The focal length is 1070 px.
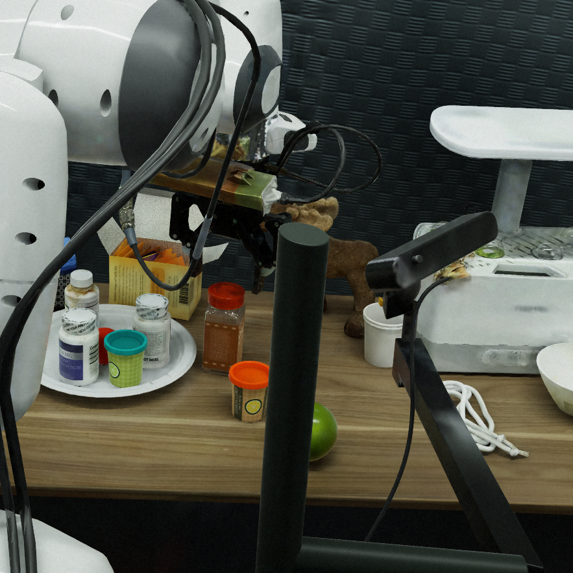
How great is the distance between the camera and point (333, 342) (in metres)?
1.394

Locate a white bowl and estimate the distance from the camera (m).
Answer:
(569, 365), 1.329 m

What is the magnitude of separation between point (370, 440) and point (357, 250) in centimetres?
27.9

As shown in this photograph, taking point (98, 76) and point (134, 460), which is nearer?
point (98, 76)

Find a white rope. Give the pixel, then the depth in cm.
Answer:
(466, 389), 126.7 cm

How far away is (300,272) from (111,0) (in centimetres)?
22.1

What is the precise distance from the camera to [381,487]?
113.0 centimetres

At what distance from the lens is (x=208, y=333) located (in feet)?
4.193

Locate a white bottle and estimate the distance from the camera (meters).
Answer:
(78, 365), 1.236 meters

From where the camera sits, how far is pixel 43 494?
109.1cm

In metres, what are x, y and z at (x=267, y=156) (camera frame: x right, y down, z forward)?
(-0.021, -0.145, 1.186)

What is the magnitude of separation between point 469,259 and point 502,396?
0.173 m

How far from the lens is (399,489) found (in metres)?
1.130

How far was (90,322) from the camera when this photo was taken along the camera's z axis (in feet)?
4.010

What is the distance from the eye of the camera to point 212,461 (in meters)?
1.147

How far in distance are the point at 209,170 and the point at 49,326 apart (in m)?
0.517

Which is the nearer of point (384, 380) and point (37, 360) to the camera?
point (37, 360)

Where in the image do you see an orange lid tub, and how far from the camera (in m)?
(243,398), 1.200 m

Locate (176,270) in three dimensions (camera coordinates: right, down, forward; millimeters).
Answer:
(-142, -20, 1380)

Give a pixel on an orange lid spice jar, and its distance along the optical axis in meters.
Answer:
(227,337), 1.275 meters

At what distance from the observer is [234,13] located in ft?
3.469

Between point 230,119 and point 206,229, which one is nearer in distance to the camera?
point 206,229
